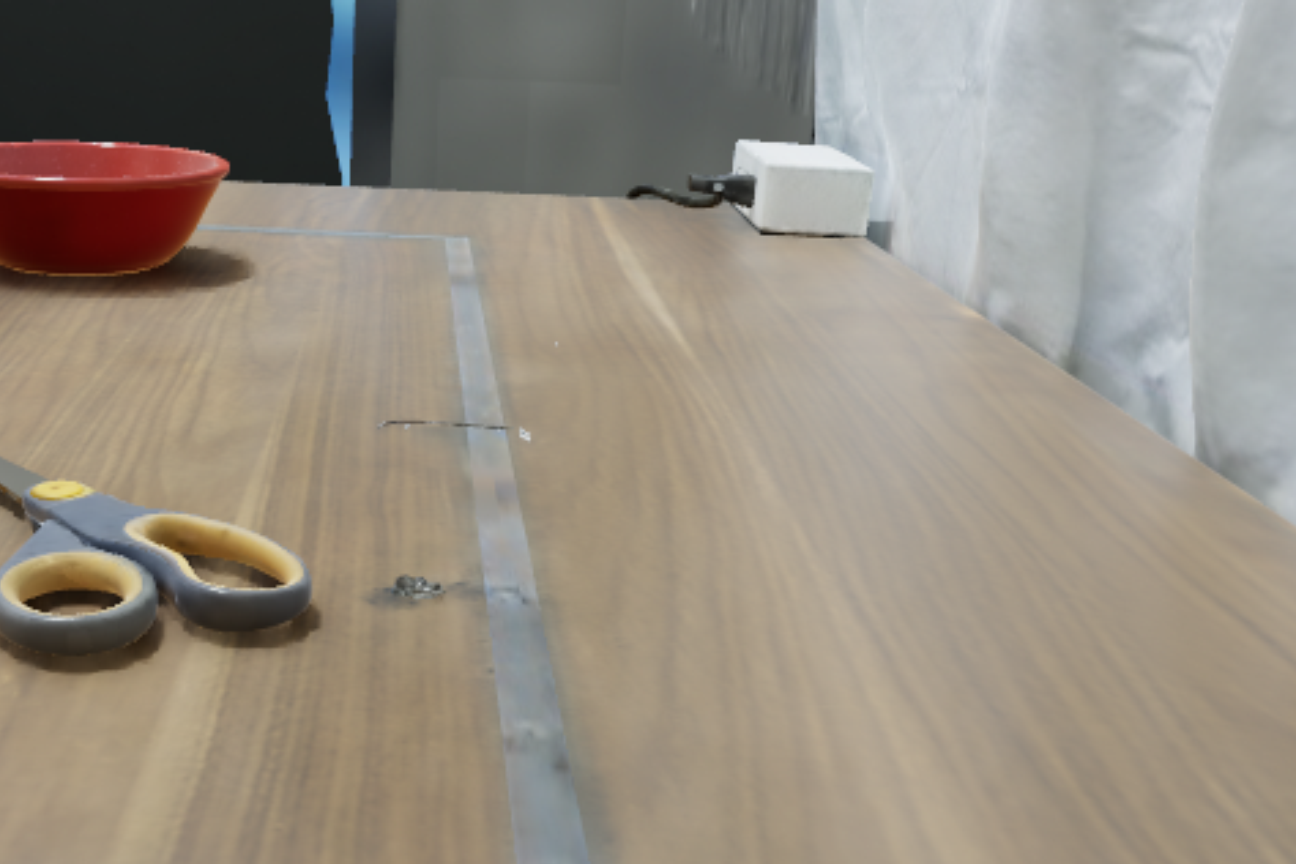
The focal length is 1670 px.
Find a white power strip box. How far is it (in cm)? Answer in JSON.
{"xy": [832, 192], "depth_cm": 108.7}
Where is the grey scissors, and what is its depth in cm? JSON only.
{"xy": [102, 548], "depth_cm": 45.8}
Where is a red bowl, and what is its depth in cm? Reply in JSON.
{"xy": [12, 217], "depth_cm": 83.7}
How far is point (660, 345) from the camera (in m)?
0.77
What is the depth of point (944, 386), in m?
0.72
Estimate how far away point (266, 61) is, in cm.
232.6
